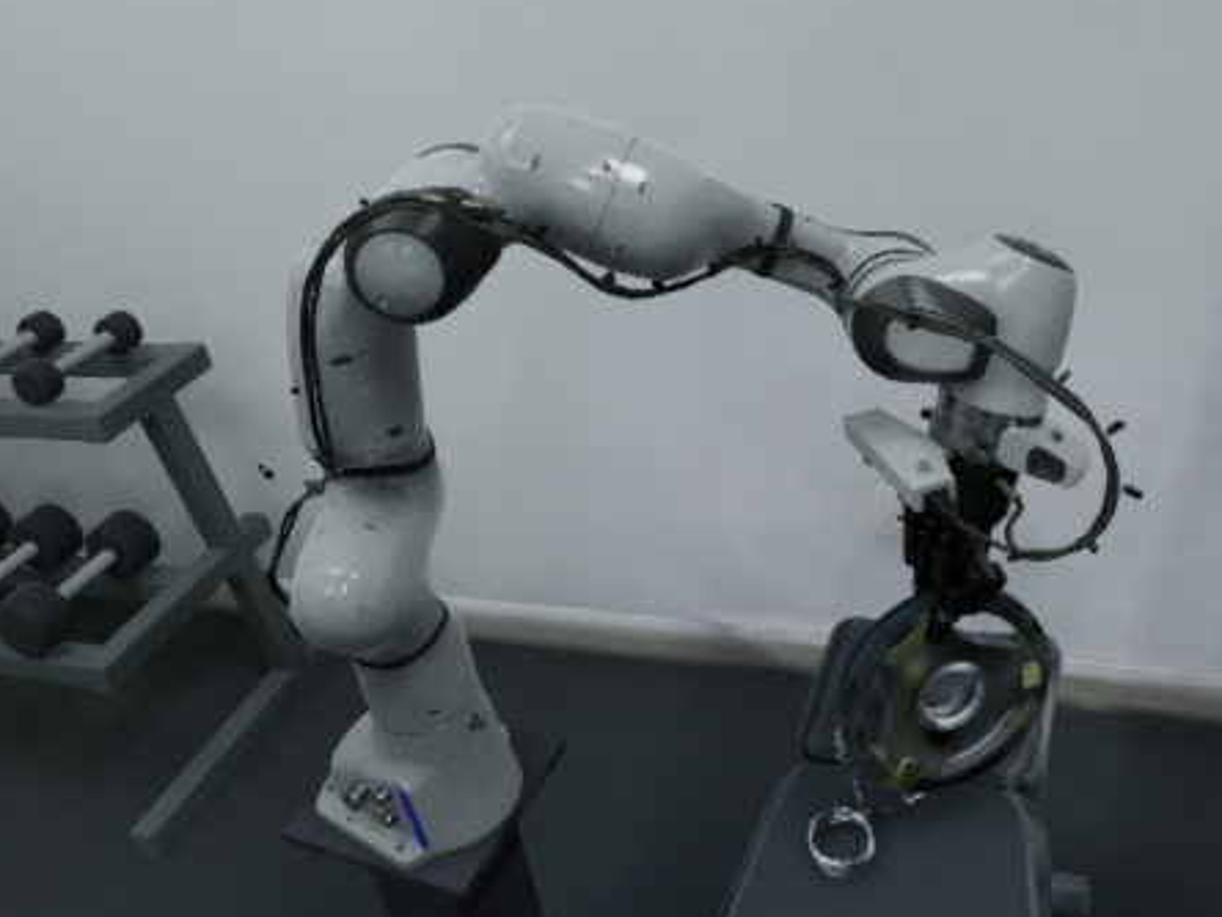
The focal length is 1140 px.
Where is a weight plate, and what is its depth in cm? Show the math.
Pixel: (992, 670)
Edge pixels: (861, 768), (1023, 606)
Size in pixels = √((1023 − 861)² + (768 − 606)²) = 229 px
Real size ≈ 20.5 cm
Depth = focal length × real size ÷ size in pixels = 1140 × 20.5 ÷ 229 = 102.1 cm
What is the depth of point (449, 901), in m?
1.195
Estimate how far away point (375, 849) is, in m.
1.152
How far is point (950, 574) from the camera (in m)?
0.968
